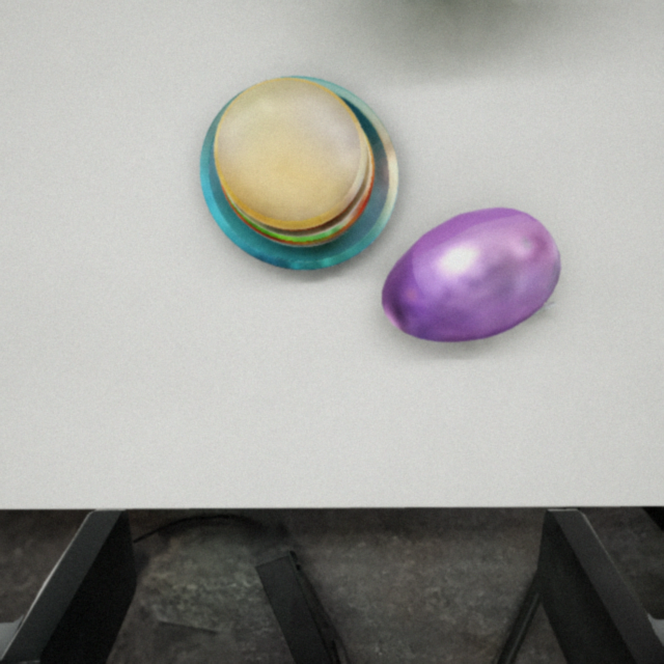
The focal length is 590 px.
> What's the distance between the spot at pixel 90,236 and the spot at pixel 201,115?
1. 1.8 inches
2. 6.6 inches
3. 3.5 inches
3
> What's the range from the camera to the purple toy vegetable near 479,264?
1. 9.7 inches
2. 22.7 inches
3. 14.9 inches
1
> Is the distance from the camera to the spot at pixel 326,256 smaller than the distance from the camera to the spot at pixel 185,591?
1. Yes
2. No
1
> How far is the spot at pixel 326,256 away from the purple toy vegetable near 479,264?
1. 17.3 inches
2. 3.3 inches
3. 5.7 inches
4. 10.0 inches
2
> How far apart are the spot at pixel 606,426 and the spot at pixel 521,516 in real space, point to point?
1. 12.2 inches
2. 35.1 inches
3. 20.7 inches
4. 7.2 inches
2
> Estimate how far from the lens the spot at pixel 521,516 is.
1. 79.4 inches
2. 141.7 inches
3. 253.0 inches
4. 44.5 inches
4
> Quick one: depth of the spot at pixel 90,236?
1. 27.3 inches
2. 12.5 inches
2
